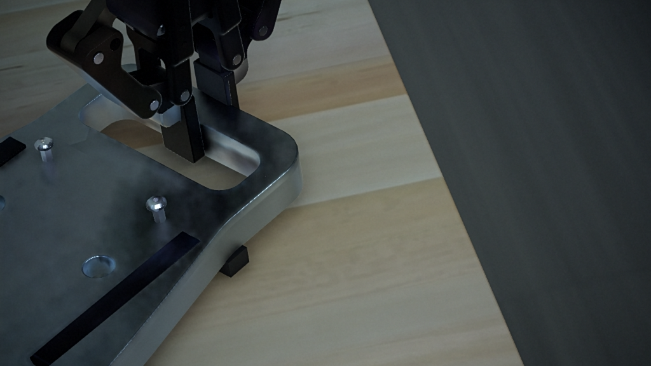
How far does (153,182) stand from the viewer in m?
0.996

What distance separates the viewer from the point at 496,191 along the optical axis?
2161mm

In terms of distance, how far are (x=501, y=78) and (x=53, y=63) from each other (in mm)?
1223

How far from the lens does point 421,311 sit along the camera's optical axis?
0.960 m

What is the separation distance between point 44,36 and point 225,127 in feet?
0.538

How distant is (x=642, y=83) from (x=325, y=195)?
129.8 centimetres

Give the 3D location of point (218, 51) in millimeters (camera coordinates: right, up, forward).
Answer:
(-49, 60, 1013)

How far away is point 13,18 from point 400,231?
272 mm

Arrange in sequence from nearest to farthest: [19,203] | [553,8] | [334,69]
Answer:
[19,203] → [334,69] → [553,8]

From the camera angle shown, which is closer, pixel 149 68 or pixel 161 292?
pixel 161 292

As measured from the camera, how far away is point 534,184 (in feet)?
7.103

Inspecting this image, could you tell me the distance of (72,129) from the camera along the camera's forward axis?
1.030 meters

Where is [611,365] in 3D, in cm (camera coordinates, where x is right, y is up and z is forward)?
(25.4, -16.2, 196.5)

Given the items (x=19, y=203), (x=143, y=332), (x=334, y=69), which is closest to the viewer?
(x=143, y=332)

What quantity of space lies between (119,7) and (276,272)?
13.8 centimetres

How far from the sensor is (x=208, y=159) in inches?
41.45

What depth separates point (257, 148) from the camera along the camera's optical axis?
1.006 meters

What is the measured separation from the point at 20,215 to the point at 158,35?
0.102 m

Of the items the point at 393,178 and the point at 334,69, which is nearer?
the point at 393,178

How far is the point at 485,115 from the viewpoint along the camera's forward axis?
2256 mm

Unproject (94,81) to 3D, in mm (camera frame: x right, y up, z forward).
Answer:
(-100, 44, 961)

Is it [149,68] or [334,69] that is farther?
[334,69]

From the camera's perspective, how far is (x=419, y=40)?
7.756 ft
